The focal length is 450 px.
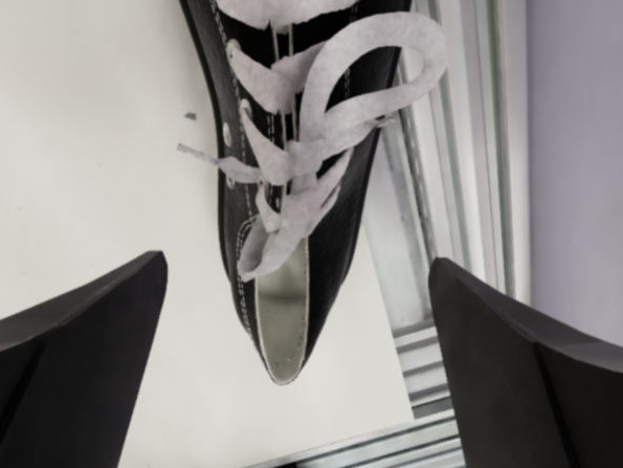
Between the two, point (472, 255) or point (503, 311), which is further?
point (472, 255)

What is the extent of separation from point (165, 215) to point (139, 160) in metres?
0.031

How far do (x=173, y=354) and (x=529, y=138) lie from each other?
10.39 inches

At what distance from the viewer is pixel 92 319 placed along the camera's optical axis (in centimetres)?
10.1

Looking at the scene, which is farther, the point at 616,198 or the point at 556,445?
the point at 616,198

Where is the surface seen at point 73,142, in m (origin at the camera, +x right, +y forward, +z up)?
(-0.104, 0.201, 0.040)

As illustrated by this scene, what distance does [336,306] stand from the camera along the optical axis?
10.90 inches

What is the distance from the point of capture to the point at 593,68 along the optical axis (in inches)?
7.82

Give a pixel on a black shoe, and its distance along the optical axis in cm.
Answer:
(291, 237), 14.1 cm

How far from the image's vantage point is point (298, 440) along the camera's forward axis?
0.358 meters

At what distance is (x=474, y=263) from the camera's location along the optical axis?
11.25 inches

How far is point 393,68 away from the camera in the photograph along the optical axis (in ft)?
0.554

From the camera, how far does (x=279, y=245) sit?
0.141 m

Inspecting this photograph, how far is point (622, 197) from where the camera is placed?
0.675ft

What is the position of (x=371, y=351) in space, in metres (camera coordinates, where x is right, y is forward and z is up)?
(0.041, 0.305, -0.080)

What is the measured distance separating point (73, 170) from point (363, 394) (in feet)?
0.795

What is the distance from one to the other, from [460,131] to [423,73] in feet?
0.330
